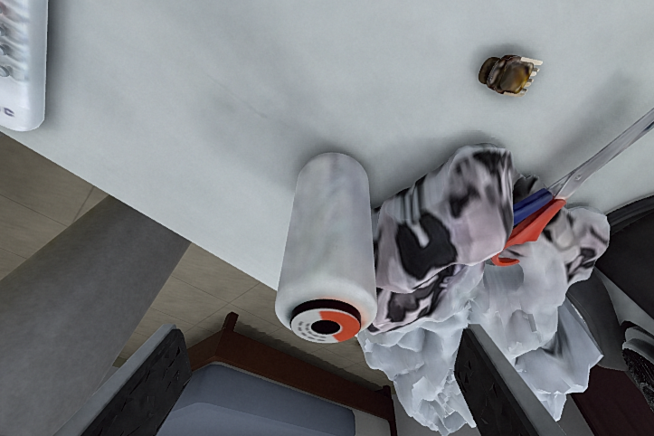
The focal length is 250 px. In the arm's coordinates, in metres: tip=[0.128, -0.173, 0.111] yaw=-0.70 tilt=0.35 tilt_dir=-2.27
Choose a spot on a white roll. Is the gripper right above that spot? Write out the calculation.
White roll: pixel (326, 196)
Where the gripper would land: (332, 176)
Gap right in the picture ≈ -0.001 m
Gap up in the picture ≈ 0.019 m (measured parallel to the ground, though from here the point appears below the landing spot)
Picture right, in the arm's axes = (cos(yaw), sin(yaw)) = (cos(-0.70), sin(-0.70)) = (0.765, -0.644)
Picture up, in the arm's axes = (-sin(yaw), cos(yaw)) = (0.644, 0.765)
Move = gap right * picture right + gap up * picture up = -0.001 * (0.765, -0.644) + 0.019 * (0.644, 0.765) = (0.011, 0.015) m
New position = tip + move = (0.128, -0.173) + (0.011, 0.015) = (0.139, -0.158) m
Length of the move = sqrt(0.011^2 + 0.015^2) = 0.019 m
Lined up (within 0.02 m)? 0.019 < 0.02, so yes
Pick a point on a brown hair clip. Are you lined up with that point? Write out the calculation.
Brown hair clip: pixel (512, 81)
Where the gripper would land: (332, 176)
Gap right in the picture ≈ 0.096 m
Gap up in the picture ≈ 0.063 m
Picture right, in the arm's axes = (cos(yaw), sin(yaw)) = (cos(-0.70), sin(-0.70)) = (0.765, -0.644)
Picture up, in the arm's axes = (-sin(yaw), cos(yaw)) = (0.644, 0.765)
Move = gap right * picture right + gap up * picture up = 0.096 * (0.765, -0.644) + 0.063 * (0.644, 0.765) = (0.114, -0.014) m
New position = tip + move = (0.128, -0.173) + (0.114, -0.014) = (0.242, -0.187) m
Length of the move = sqrt(0.114^2 + (-0.014)^2) = 0.115 m
Lined up (within 0.02 m)? 0.115 >= 0.02, so no
